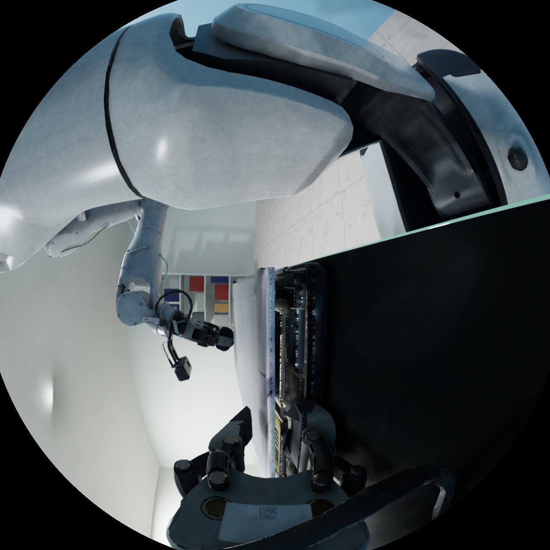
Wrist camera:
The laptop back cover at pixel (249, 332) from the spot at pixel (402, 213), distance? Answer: Around 52.0 cm
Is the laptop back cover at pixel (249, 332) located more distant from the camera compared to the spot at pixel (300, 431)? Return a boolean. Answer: True
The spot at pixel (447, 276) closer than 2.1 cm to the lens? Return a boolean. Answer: False
